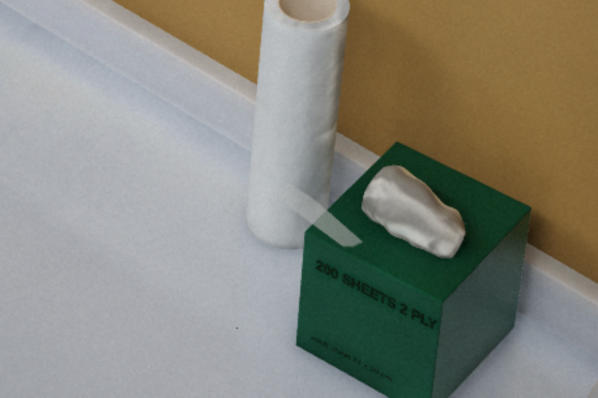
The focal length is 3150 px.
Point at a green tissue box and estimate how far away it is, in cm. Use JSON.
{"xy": [391, 299], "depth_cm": 213.9}
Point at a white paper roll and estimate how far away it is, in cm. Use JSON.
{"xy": [310, 85], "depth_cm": 219.2}
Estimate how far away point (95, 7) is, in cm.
241.8
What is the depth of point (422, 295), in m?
2.117
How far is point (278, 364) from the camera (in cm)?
221.3
